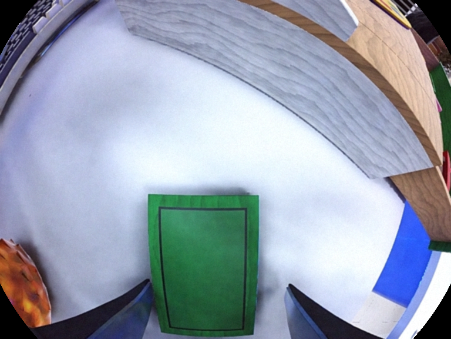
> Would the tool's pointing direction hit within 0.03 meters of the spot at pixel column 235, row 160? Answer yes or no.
no
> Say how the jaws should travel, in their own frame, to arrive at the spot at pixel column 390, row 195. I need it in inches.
right: 4.8 inches, up: 1.4 inches, forward: 0.9 inches
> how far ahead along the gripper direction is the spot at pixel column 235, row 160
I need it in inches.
0.9 inches
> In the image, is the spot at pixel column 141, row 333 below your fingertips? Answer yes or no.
yes
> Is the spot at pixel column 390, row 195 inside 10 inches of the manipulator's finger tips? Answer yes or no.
yes
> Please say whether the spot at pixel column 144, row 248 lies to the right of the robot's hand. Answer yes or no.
no
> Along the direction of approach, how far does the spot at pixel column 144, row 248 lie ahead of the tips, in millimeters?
9 millimeters
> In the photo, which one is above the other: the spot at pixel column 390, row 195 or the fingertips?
the spot at pixel column 390, row 195
